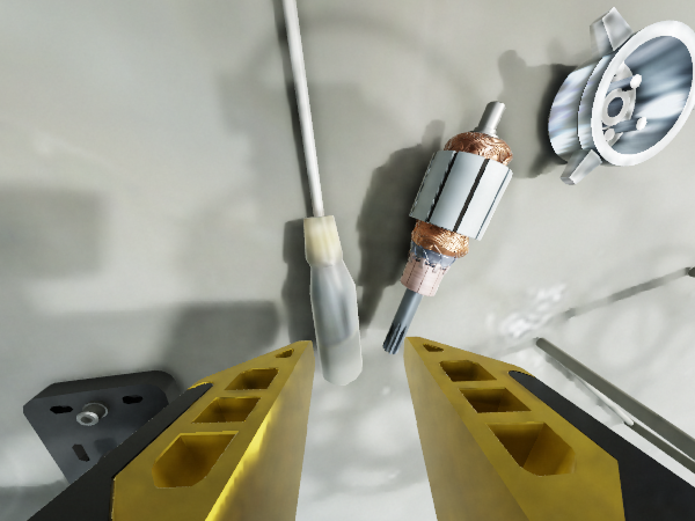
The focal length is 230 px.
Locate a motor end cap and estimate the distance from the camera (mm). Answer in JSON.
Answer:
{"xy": [591, 129], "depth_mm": 102}

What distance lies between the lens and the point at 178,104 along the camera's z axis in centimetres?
10.4

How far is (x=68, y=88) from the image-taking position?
0.322ft

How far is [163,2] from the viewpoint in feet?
0.30

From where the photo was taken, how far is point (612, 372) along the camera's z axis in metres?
0.21

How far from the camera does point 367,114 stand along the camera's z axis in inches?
4.51

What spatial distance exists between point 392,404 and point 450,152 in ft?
0.60

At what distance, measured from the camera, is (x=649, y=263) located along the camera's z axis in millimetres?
172

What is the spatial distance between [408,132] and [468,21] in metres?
0.06

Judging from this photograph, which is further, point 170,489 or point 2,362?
point 2,362

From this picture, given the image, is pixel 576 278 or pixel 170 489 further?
pixel 576 278

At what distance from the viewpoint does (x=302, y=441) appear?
0.08 meters

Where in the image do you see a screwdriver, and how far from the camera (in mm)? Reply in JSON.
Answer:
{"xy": [337, 356], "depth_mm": 129}

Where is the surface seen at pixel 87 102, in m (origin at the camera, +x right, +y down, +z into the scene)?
(-0.110, -0.068, 0.100)

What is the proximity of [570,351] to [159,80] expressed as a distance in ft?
1.07

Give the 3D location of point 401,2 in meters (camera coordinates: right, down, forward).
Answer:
(0.025, -0.117, 0.102)

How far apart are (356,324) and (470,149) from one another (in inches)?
4.03

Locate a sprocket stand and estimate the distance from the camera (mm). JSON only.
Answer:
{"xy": [623, 400], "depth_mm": 129}

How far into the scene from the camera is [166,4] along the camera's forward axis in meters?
0.09

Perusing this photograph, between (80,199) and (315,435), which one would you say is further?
(315,435)
